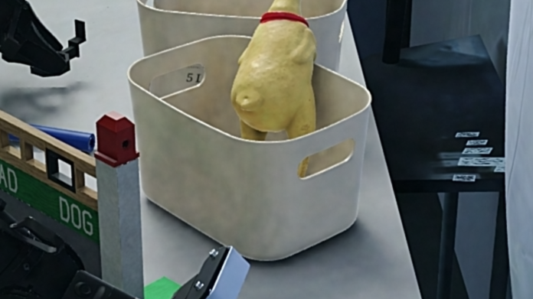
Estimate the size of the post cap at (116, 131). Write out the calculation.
Real size ≈ 4.8 cm
Opposite edges: (116, 112), (116, 166)
Size in pixels = 166 - 112 = 54 px
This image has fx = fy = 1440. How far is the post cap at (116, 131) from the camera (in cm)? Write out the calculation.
Depth = focal length · real size / size in pixels = 1440 · 4.8 / 54 = 128.0 cm
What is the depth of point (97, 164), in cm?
129.0
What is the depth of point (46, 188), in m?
1.379
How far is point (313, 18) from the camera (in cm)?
164.1
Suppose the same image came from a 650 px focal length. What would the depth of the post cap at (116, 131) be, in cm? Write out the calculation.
Depth = focal length · real size / size in pixels = 650 · 4.8 / 54 = 57.8 cm
